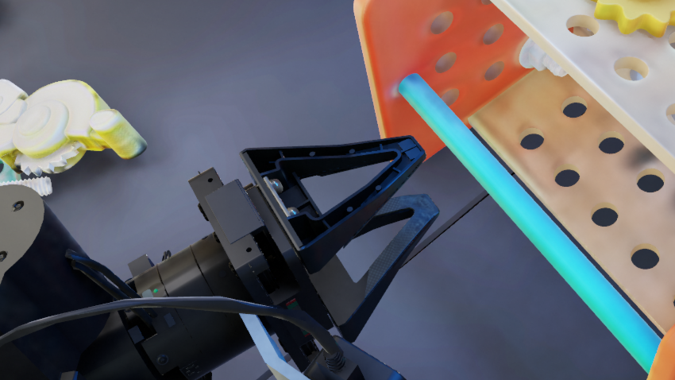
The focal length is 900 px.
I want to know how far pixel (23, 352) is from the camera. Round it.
Close to 34 cm.
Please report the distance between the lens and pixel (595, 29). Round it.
45 cm from the camera.
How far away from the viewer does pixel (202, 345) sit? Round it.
Around 40 cm.
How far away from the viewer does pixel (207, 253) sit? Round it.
Looks like 41 cm.
